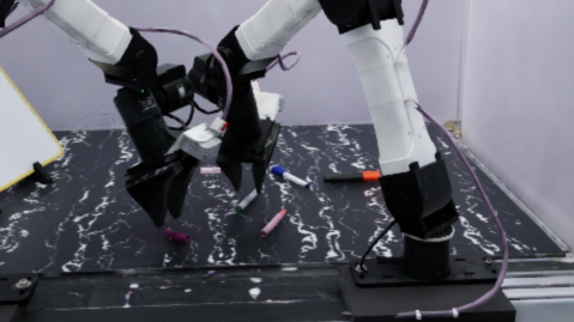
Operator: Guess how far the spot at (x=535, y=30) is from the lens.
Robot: 1.238 m.
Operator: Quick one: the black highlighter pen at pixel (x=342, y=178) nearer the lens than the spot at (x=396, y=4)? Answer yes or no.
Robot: No.
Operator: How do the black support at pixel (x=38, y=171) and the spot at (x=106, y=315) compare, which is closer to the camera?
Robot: The spot at (x=106, y=315).
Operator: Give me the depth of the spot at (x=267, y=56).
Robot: 1.102 m.
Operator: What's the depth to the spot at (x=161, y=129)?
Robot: 1.080 m.
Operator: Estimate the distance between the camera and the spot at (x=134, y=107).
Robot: 1.068 m.
